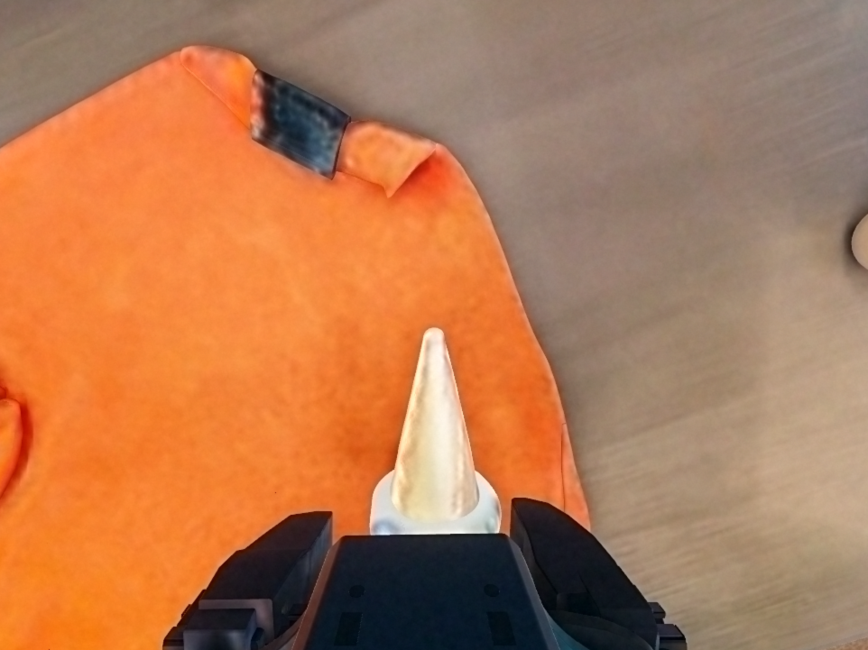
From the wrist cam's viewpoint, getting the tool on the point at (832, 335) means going up.
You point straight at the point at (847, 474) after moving 16 cm to the right and 0 cm up.
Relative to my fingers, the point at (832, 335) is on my right.
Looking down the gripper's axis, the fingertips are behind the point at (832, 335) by 3 cm.
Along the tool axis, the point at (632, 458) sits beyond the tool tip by 3 cm.
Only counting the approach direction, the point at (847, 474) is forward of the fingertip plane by 3 cm.
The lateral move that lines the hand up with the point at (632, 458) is 8 cm to the right.
